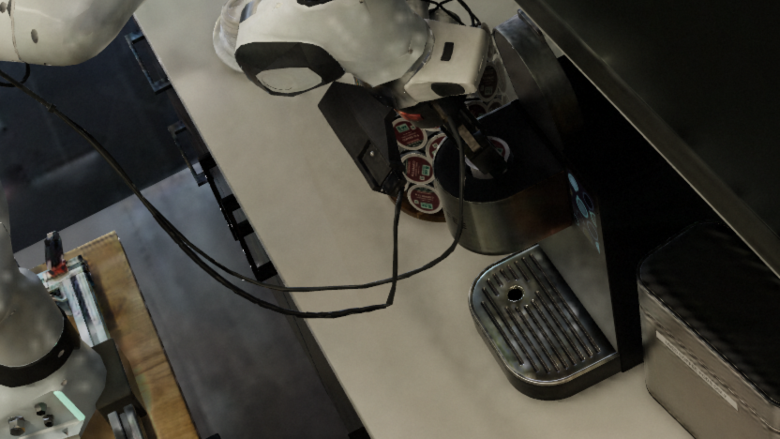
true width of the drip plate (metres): 0.12
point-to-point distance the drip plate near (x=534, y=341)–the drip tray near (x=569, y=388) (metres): 0.07
